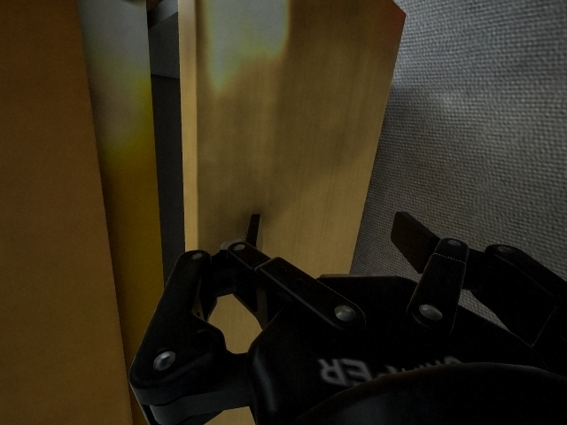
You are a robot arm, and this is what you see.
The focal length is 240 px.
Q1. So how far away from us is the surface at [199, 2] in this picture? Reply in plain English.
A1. From the viewpoint of this photo, the surface at [199, 2] is 0.10 meters away.

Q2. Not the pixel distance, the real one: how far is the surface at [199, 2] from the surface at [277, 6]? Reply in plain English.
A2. The Euclidean distance from the surface at [199, 2] to the surface at [277, 6] measures 0.05 meters.

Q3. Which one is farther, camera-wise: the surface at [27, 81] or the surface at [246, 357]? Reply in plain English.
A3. When the surface at [27, 81] and the surface at [246, 357] are compared by camera distance, the farther is the surface at [27, 81].

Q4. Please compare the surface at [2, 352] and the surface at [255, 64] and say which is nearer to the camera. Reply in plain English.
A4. Depth-wise, of the surface at [2, 352] and the surface at [255, 64], the nearer is the surface at [255, 64].

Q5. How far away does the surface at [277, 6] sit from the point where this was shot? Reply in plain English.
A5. The surface at [277, 6] is at a depth of 0.12 meters.

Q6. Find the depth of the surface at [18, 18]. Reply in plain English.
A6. In camera coordinates, the surface at [18, 18] has a depth of 0.13 meters.

